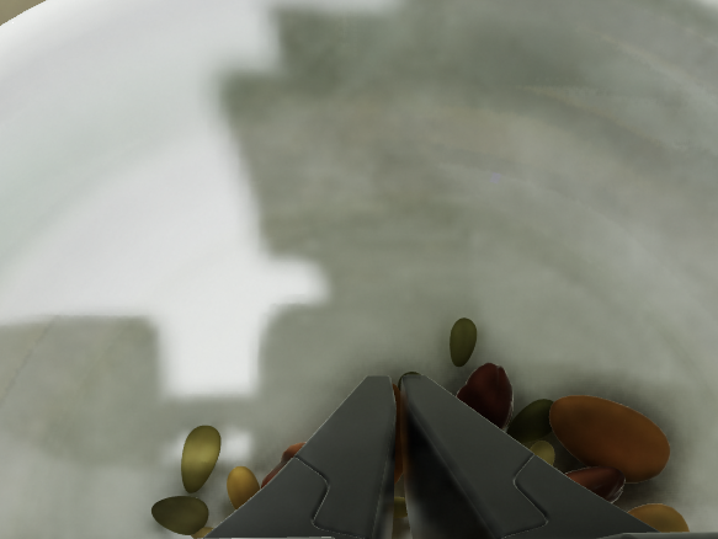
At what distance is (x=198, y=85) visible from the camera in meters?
0.095

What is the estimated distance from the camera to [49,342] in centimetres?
10.7

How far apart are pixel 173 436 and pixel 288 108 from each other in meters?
0.062

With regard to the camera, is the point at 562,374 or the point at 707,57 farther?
the point at 562,374

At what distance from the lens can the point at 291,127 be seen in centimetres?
10.6

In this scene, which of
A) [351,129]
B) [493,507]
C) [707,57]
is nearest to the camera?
[493,507]

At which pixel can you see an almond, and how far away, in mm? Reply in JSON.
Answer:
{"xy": [628, 428], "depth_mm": 114}

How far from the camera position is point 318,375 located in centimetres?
12.4

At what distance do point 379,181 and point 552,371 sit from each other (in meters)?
0.048

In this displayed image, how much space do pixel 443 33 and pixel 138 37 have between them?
0.042m

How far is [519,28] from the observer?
91 mm

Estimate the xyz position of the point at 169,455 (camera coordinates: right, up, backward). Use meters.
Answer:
(-0.034, -0.034, -0.120)

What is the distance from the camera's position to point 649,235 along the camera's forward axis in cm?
11.0

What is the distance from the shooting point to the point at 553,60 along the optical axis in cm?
9.4

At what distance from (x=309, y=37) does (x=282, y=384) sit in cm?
6.3

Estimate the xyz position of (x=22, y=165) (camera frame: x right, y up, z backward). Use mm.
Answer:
(-45, 14, -90)

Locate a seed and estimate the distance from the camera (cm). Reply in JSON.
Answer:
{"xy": [196, 451], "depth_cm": 11.8}

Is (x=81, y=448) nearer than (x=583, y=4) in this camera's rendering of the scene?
No

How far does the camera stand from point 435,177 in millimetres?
116
